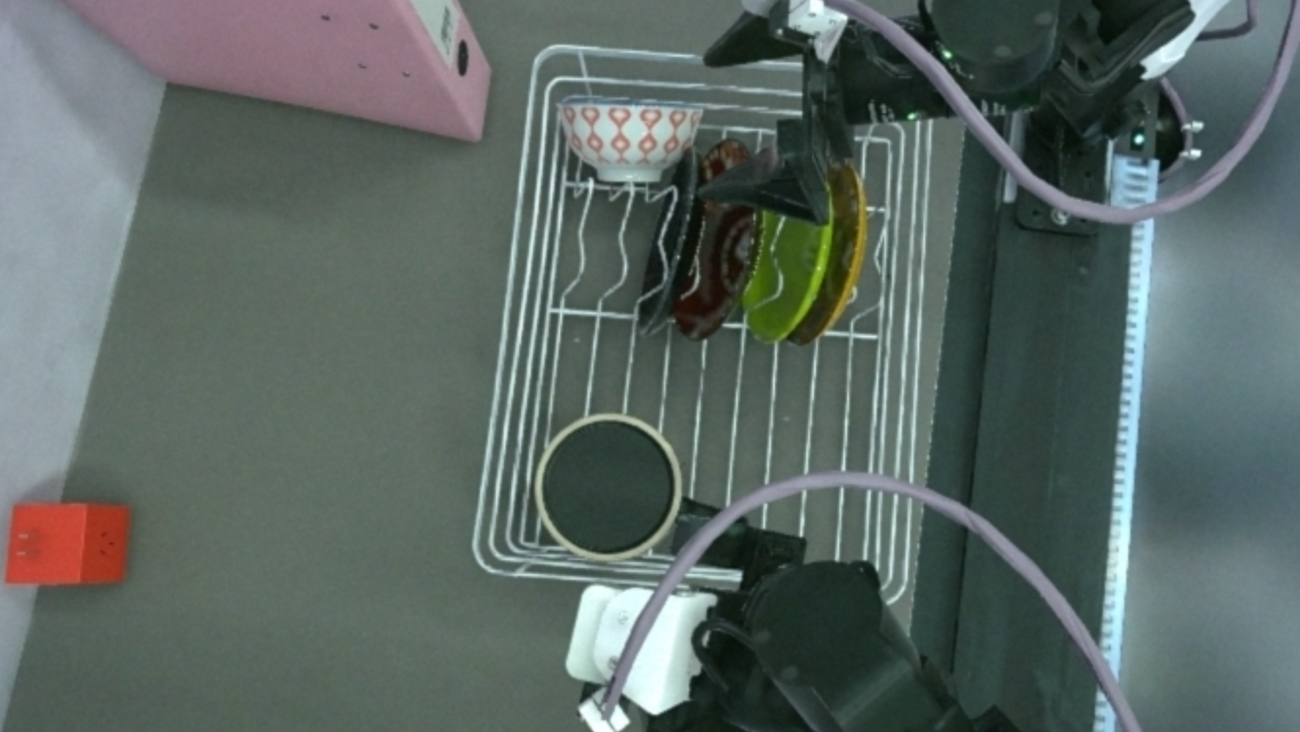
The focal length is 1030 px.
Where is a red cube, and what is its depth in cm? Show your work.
Pixel: (36, 539)
Edges: (67, 504), (67, 583)
Apparent span = 583 − 504 = 79 px
True span ≈ 6.0 cm
Distance from the camera = focal length × true span / apparent span = 1030 × 6.0 / 79 = 78.2 cm
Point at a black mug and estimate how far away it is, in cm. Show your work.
Pixel: (629, 487)
Edges: (563, 429), (654, 546)
Apparent span = √((654 − 563)² + (546 − 429)²) = 148 px
True span ≈ 10.2 cm
Distance from the camera = focal length × true span / apparent span = 1030 × 10.2 / 148 = 71.0 cm
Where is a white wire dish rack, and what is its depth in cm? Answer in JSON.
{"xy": [539, 57], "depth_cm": 79.4}
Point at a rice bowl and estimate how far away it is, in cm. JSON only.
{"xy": [594, 133], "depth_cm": 78.2}
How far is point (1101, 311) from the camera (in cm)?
86.6
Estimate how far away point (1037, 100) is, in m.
0.55
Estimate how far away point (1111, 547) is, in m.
0.83
